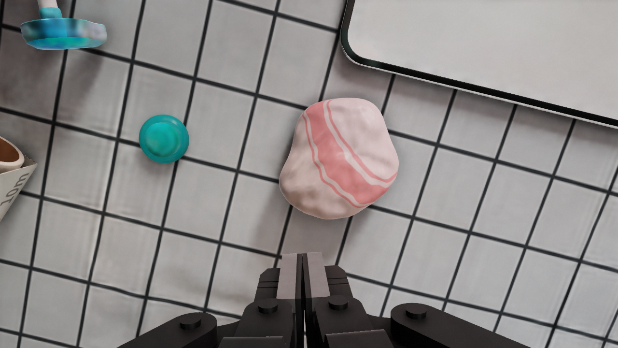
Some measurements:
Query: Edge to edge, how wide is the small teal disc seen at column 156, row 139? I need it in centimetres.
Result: approx. 2.9 cm
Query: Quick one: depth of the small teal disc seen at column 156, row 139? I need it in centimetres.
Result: approx. 26.2 cm
